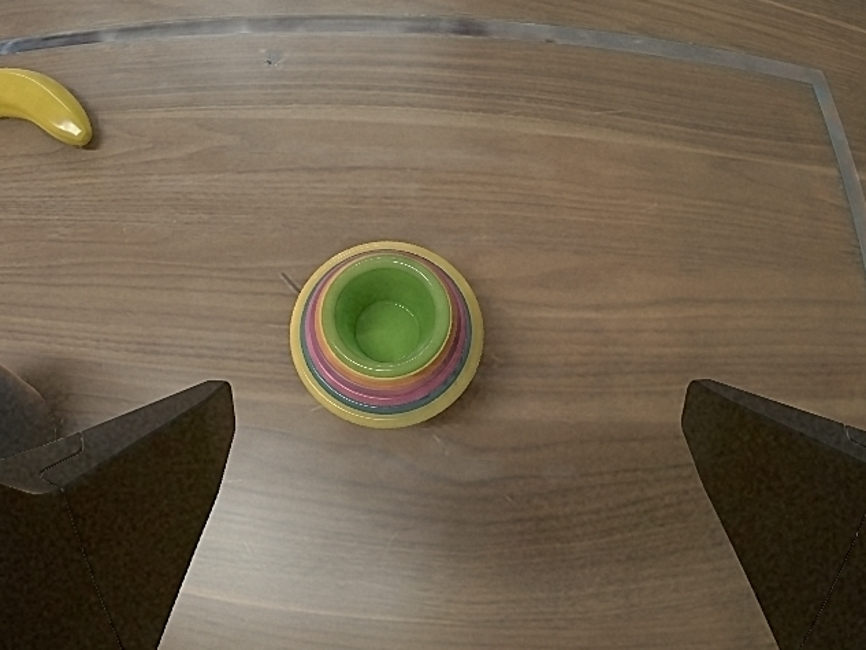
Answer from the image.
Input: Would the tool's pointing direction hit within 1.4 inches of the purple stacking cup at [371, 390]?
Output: no
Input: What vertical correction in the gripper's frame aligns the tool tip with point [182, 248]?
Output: 0.8 inches down
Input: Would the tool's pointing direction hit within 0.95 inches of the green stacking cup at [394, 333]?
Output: no
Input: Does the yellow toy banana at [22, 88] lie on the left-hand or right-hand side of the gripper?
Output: left
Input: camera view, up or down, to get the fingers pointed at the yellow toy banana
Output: up
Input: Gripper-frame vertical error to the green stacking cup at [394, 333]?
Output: 1.7 inches down
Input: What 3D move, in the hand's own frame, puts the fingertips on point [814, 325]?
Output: 9.5 inches to the right, 2.5 inches down and 7.9 inches forward
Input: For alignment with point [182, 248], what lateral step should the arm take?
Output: 5.7 inches to the left
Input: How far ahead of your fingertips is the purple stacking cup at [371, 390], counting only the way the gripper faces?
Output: about 4.8 inches
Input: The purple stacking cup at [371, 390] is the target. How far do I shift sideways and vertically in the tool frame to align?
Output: 1.1 inches to the left and 2.2 inches down
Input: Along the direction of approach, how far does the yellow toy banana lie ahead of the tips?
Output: about 10.3 inches
